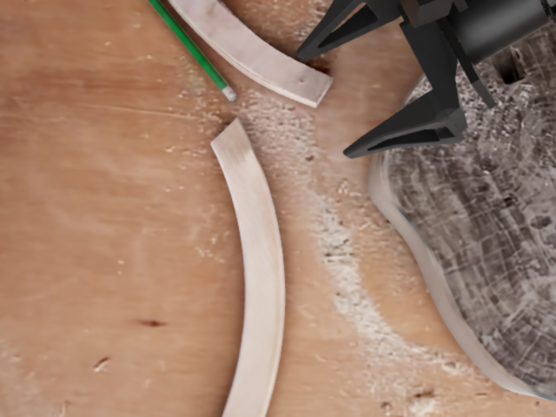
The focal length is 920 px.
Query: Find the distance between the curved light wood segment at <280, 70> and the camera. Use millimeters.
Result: 800
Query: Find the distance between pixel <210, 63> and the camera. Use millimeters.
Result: 815
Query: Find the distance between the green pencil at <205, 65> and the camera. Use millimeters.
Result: 812
